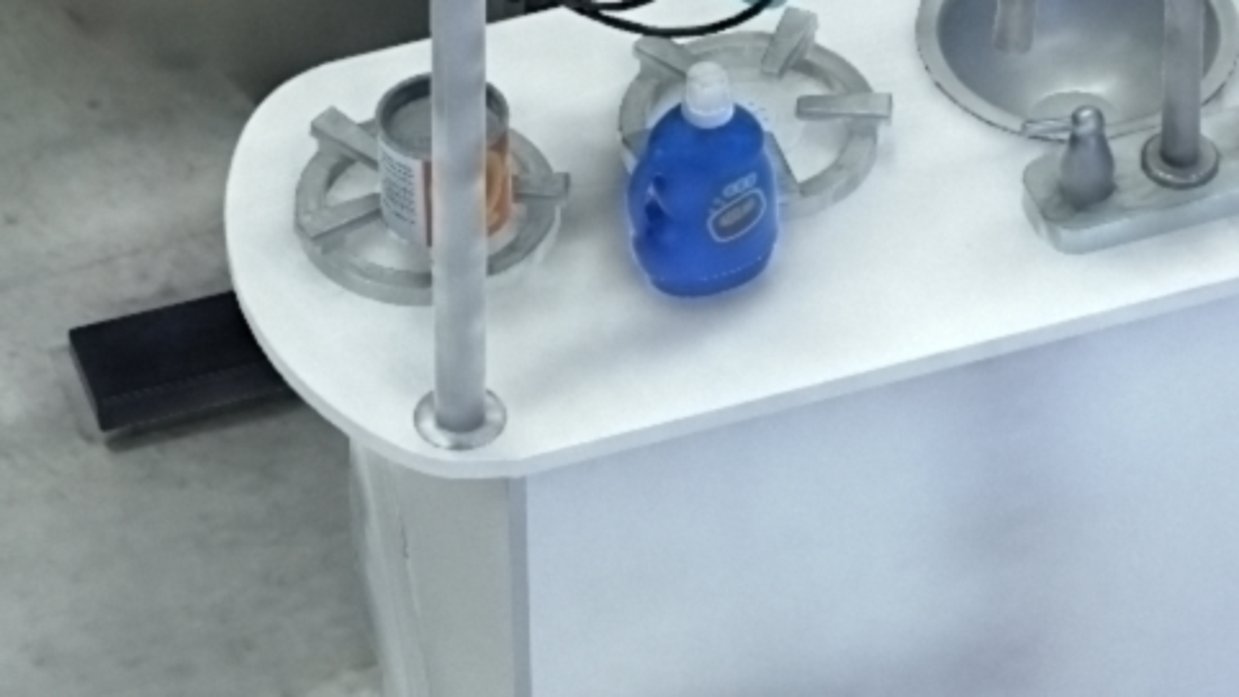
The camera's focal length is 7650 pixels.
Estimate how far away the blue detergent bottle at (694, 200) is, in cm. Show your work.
Real size ≈ 7.5 cm
Edge pixels: (625, 200), (775, 200)
Size in the image = 775 - 625 = 150 px
Depth = focal length × real size / size in the image = 7650 × 7.5 / 150 = 382.5 cm
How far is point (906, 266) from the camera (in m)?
3.75
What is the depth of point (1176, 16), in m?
3.71
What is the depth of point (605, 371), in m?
3.70
